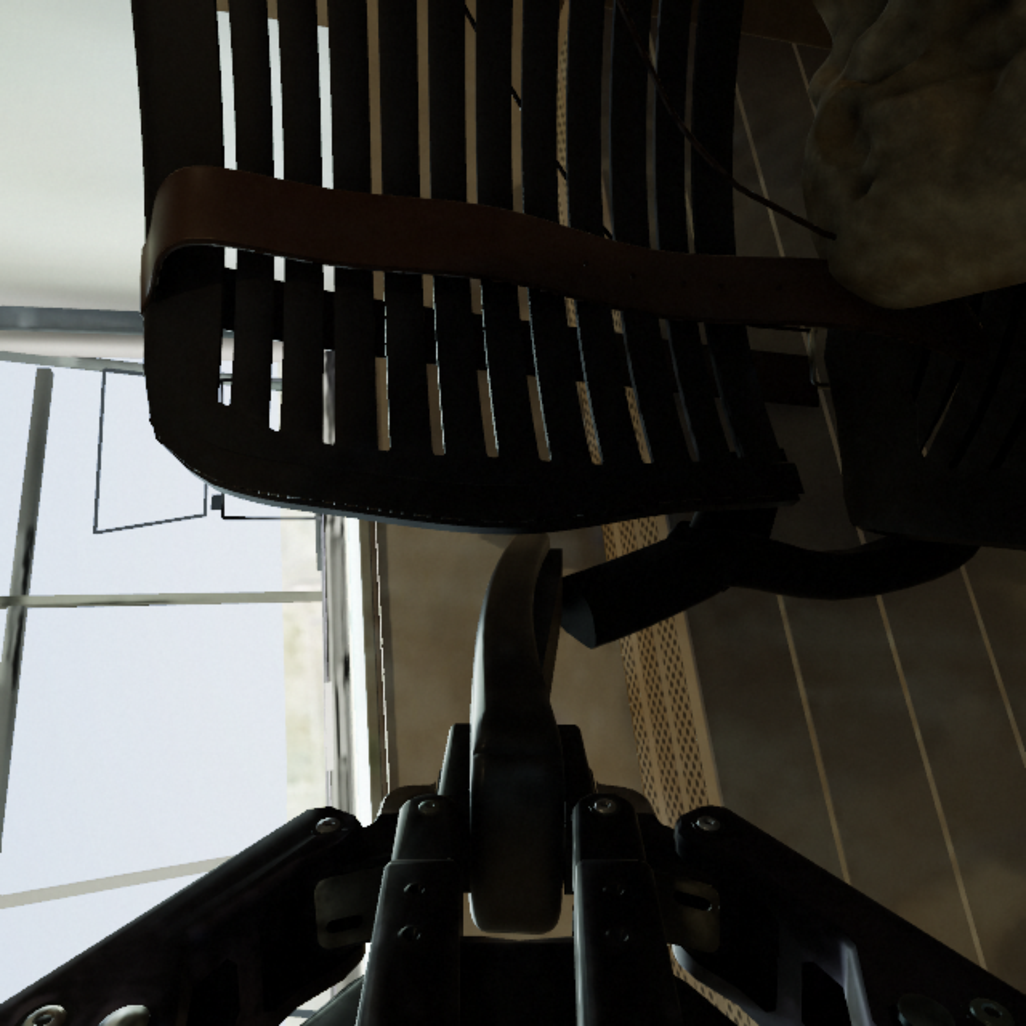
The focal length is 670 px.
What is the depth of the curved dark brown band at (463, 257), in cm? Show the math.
Actual span: about 34.7 cm
Edge pixels: (146, 240), (833, 277)
Span in pixels = sqrt((833 - 146)^2 + (277 - 240)^2) = 688 px
Depth = focal length * actual span / span in pixels = 670 * 34.7 / 688 = 33.8 cm
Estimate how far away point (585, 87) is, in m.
0.36
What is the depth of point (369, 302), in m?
0.35
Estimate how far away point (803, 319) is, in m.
0.35
